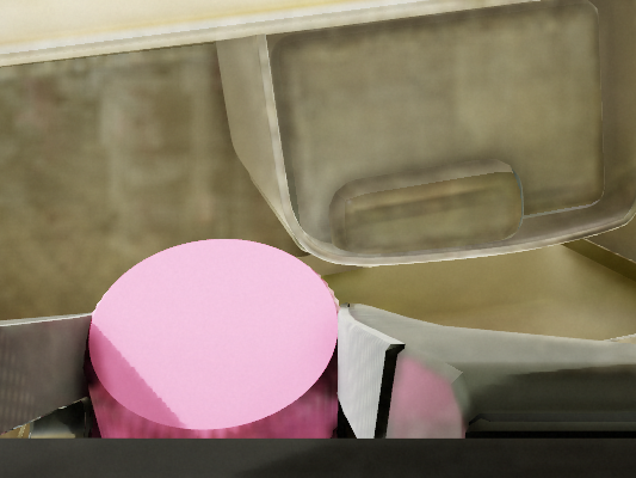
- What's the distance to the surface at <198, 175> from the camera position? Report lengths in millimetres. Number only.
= 568
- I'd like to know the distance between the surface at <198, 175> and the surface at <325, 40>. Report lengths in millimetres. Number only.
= 235
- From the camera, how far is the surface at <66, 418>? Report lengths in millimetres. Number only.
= 100
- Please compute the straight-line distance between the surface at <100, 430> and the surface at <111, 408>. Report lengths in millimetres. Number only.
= 12
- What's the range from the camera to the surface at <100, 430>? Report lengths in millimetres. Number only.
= 101
